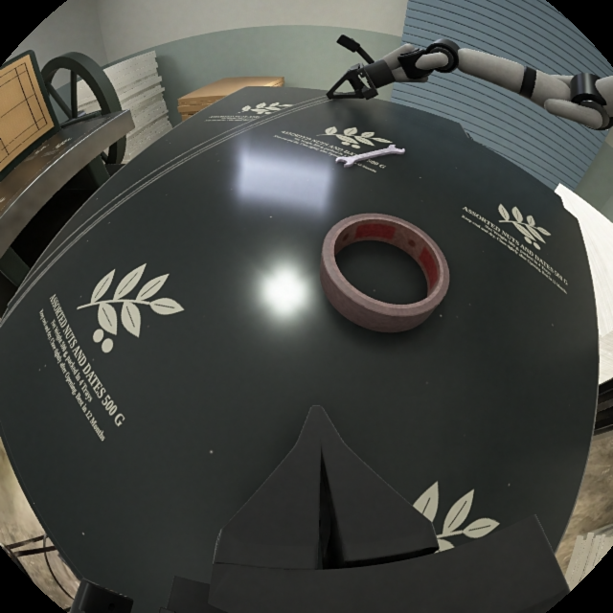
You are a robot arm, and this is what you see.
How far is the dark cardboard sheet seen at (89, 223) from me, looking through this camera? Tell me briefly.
Maybe 23.7 cm.
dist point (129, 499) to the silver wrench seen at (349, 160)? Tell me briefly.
37.7 cm or so.
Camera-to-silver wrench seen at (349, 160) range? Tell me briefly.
About 28.4 cm from the camera.
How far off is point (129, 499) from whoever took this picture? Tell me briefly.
Looks like 11.0 cm.
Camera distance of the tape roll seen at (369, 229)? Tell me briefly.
About 20.9 cm from the camera.
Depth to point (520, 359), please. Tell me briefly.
16.6 cm or so.
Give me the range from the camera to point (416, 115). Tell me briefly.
About 44.0 cm.
